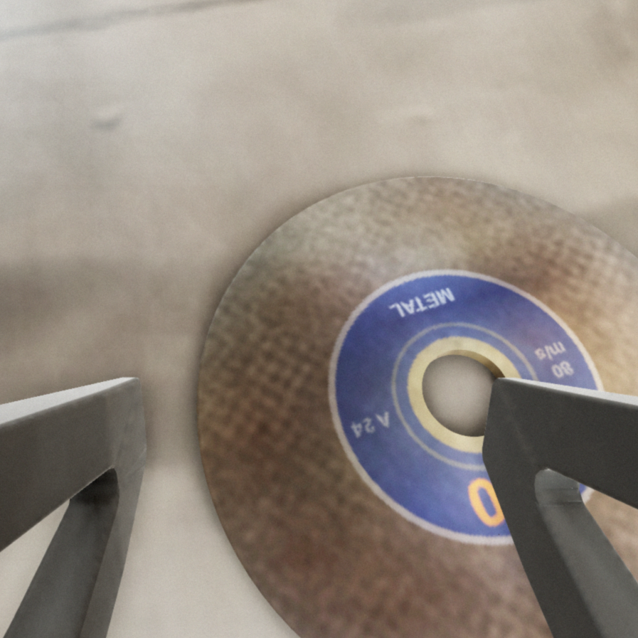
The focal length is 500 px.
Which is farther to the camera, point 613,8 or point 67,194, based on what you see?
point 613,8

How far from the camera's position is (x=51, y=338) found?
9.6cm

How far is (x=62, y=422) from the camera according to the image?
0.150 ft

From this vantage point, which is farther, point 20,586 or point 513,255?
point 513,255

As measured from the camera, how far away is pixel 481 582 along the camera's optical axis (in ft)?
0.278

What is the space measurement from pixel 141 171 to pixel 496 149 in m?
0.085

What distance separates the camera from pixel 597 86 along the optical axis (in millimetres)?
137

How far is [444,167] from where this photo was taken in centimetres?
12.2

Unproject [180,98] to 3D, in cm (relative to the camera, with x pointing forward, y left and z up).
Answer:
(12.3, 3.6, 5.6)

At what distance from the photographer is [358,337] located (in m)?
0.099

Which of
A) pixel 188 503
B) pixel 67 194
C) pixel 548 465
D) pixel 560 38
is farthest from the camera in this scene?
pixel 560 38

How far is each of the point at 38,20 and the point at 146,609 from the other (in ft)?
0.485

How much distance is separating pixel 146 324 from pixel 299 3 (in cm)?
10.4

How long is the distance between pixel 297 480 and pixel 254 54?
10.9 cm

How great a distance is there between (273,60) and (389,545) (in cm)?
11.8

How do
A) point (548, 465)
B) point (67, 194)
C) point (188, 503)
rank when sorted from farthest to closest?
point (67, 194) > point (188, 503) > point (548, 465)

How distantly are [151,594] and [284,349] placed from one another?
0.155 feet

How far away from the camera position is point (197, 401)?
0.300 feet

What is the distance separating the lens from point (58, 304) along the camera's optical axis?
0.099m

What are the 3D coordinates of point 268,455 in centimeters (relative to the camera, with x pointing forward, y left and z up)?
(8.9, 0.9, -2.4)

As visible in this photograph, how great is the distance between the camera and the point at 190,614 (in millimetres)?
81

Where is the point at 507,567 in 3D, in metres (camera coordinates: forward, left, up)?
(0.086, -0.030, -0.040)
